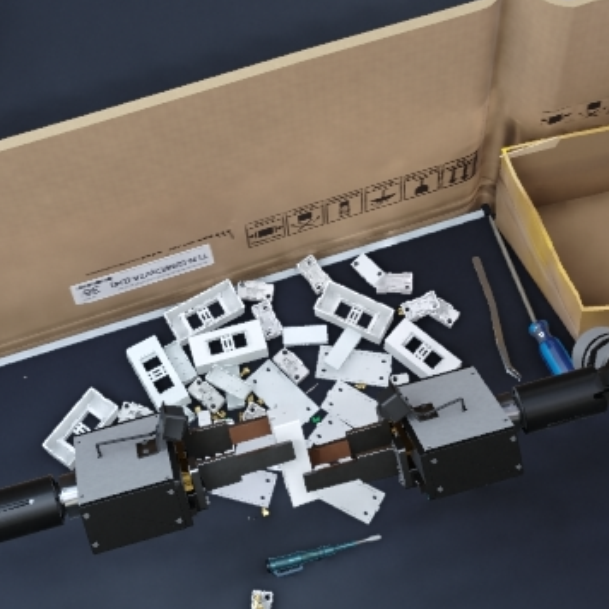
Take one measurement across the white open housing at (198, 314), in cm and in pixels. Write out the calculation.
Real size ≈ 7.8 cm
Opposite edges: (172, 329), (237, 294)
Size in pixels = √((237 - 172)² + (329 - 294)²) = 74 px
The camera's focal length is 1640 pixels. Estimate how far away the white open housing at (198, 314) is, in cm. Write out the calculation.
Distance = focal length × real size / size in pixels = 1640 × 7.8 / 74 = 172.9 cm
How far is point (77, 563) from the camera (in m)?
1.655
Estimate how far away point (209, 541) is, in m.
1.667
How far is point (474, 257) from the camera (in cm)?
178.6
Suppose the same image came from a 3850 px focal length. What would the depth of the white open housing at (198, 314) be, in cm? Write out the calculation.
Distance = focal length × real size / size in pixels = 3850 × 7.8 / 74 = 405.8 cm
